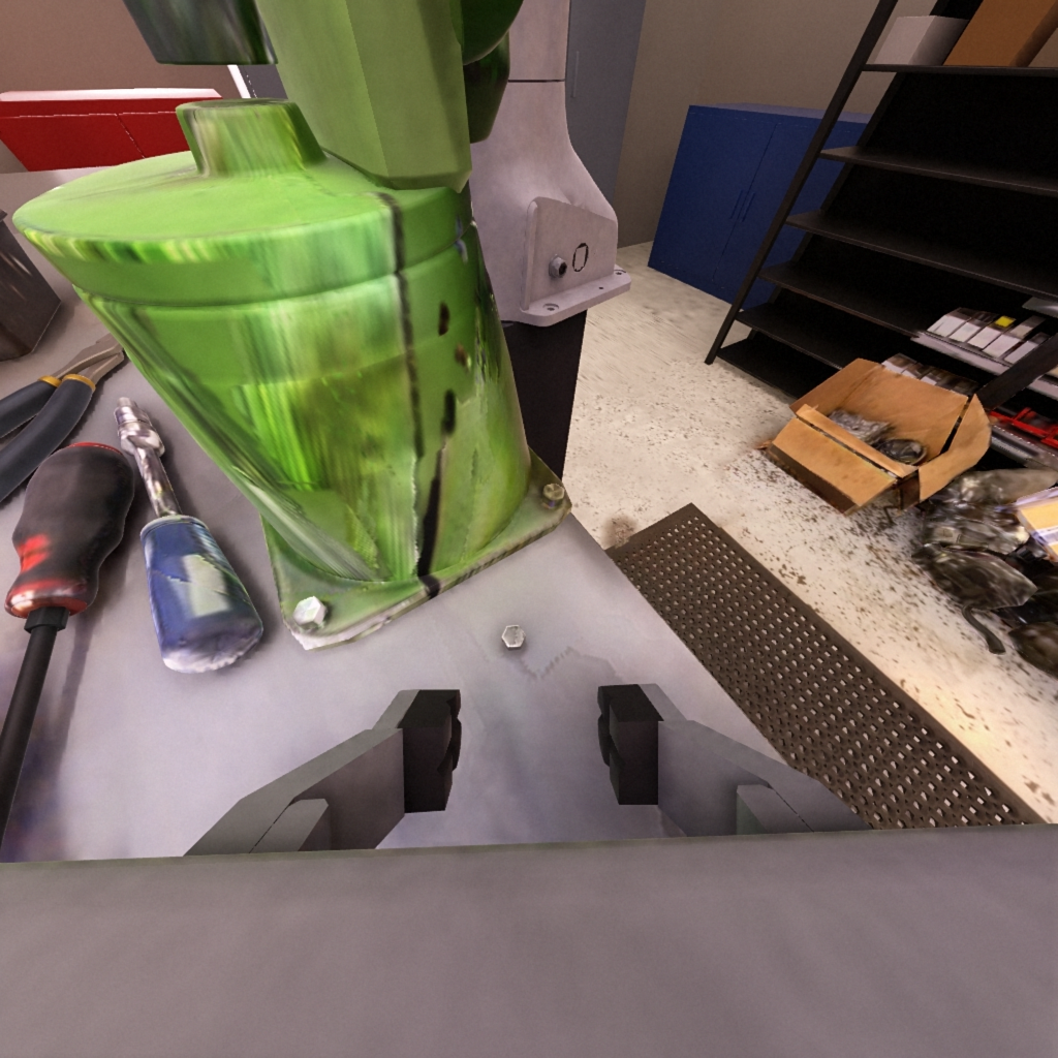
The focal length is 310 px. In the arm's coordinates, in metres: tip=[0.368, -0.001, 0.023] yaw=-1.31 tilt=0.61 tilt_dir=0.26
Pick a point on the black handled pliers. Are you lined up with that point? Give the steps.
Black handled pliers: pixel (48, 397)
Where the gripper would land if it went straight down: (527, 717)
Error right in the image ≈ -0.352 m
Error up in the image ≈ 0.211 m
Image right, in the arm's axes = (cos(yaw), sin(yaw)) = (cos(-1.31), sin(-1.31)) = (0.258, -0.966)
Image up, in the arm's axes = (-sin(yaw), cos(yaw)) = (0.966, 0.258)
Move = error right · image right + error up · image up = -0.352 · (0.258, -0.966) + 0.211 · (0.966, 0.258) = (0.113, 0.394) m
Goal = tip + move = (0.368, -0.001) + (0.113, 0.394) = (0.481, 0.393) m
Distance to move = √(0.113² + 0.394²) = 0.410 m
Lined up (within 0.02 m)? 0.410 ≥ 0.02, so no
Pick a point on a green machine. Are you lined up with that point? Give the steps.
Green machine: pixel (331, 408)
Where the gripper would land if it went straight down: (527, 717)
Error right in the image ≈ -0.053 m
Error up in the image ≈ 0.072 m
Image right, in the arm's axes = (cos(yaw), sin(yaw)) = (cos(-1.31), sin(-1.31)) = (0.258, -0.966)
Image up, in the arm's axes = (-sin(yaw), cos(yaw)) = (0.966, 0.258)
Move = error right · image right + error up · image up = -0.053 · (0.258, -0.966) + 0.072 · (0.966, 0.258) = (0.056, 0.070) m
Goal = tip + move = (0.368, -0.001) + (0.056, 0.070) = (0.424, 0.069) m
Distance to move = √(0.056² + 0.070²) = 0.090 m
Lined up (within 0.02 m)? 0.090 ≥ 0.02, so no
